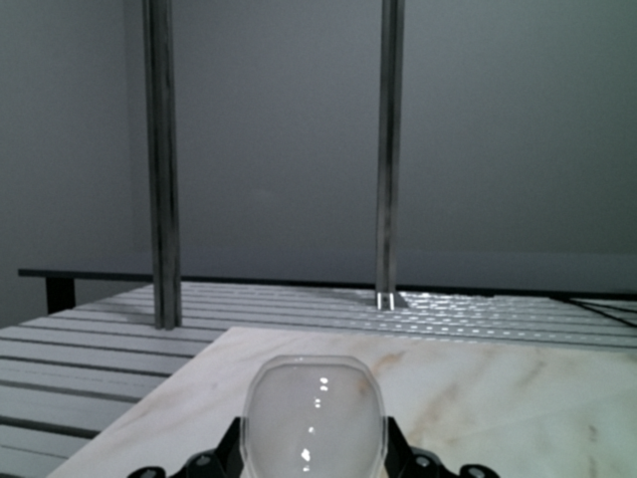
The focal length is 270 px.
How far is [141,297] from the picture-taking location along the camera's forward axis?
0.640 m

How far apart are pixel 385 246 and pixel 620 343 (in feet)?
1.238

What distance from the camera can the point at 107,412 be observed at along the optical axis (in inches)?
9.99

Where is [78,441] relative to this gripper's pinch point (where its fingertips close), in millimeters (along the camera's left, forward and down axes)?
(195, 62, 56)

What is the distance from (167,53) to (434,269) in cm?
98.5

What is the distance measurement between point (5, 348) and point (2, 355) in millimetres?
26

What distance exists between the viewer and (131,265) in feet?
3.597

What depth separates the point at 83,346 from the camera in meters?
0.395

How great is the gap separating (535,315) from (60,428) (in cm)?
71.0

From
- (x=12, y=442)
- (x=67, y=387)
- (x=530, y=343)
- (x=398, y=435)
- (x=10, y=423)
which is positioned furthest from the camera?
(x=530, y=343)

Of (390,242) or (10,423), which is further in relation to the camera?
(390,242)

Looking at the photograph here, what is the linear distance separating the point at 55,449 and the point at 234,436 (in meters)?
0.201

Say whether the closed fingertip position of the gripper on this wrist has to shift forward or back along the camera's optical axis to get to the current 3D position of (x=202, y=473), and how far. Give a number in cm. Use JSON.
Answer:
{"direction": "back", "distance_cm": 5.8}

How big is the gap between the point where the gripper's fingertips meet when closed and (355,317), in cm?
35.9

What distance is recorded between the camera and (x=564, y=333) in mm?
436

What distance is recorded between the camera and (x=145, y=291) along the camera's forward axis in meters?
0.695

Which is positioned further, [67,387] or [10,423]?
[67,387]

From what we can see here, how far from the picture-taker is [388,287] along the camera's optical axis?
564mm

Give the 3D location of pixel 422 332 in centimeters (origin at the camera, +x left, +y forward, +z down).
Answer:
(-17.1, 44.1, 15.3)

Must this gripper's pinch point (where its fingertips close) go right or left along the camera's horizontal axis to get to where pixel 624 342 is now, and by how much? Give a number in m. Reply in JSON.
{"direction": "right", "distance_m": 0.463}

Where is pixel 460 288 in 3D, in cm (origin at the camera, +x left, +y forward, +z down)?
(-39.2, 74.2, 13.6)

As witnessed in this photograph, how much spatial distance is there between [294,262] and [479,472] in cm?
109.2

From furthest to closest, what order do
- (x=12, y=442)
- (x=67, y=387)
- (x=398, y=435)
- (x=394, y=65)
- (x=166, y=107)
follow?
(x=394, y=65)
(x=166, y=107)
(x=67, y=387)
(x=12, y=442)
(x=398, y=435)

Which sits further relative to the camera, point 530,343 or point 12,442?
point 530,343

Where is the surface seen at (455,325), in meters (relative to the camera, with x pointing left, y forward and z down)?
(-0.242, 0.474, 0.152)

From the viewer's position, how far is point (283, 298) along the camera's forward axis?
2.076 feet

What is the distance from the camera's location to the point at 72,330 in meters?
0.452
